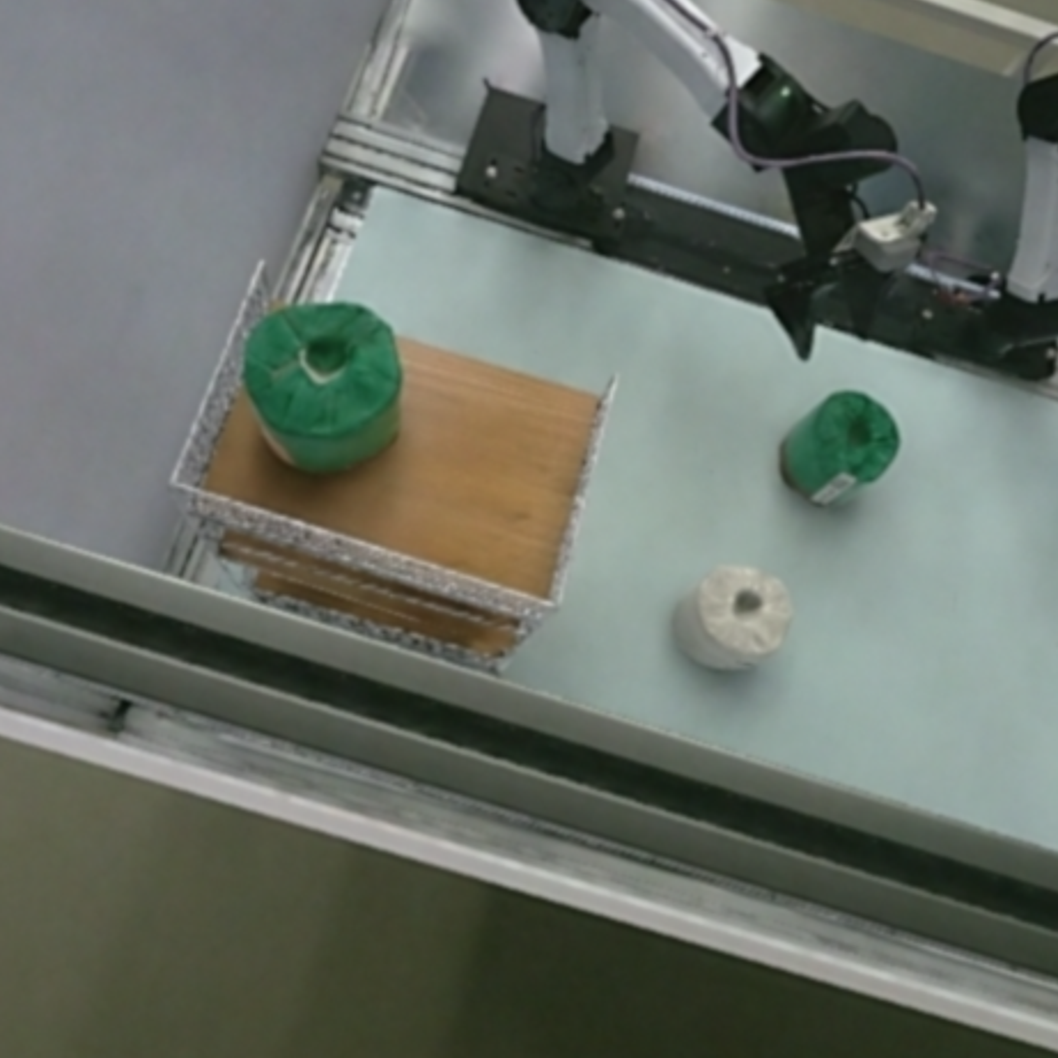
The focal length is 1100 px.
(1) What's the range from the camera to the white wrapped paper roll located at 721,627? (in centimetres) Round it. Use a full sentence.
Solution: The white wrapped paper roll located at 721,627 sits about 120 centimeters away.
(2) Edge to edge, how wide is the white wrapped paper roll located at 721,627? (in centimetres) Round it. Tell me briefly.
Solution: Looks like 14 centimeters.
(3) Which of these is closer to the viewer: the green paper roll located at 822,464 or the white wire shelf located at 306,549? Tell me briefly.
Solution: The white wire shelf is nearer the lens.
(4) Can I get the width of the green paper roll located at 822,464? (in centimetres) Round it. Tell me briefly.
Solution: The green paper roll located at 822,464: about 11 centimeters.
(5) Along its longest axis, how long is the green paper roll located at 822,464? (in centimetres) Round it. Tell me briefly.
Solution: Around 16 centimeters, longest side.
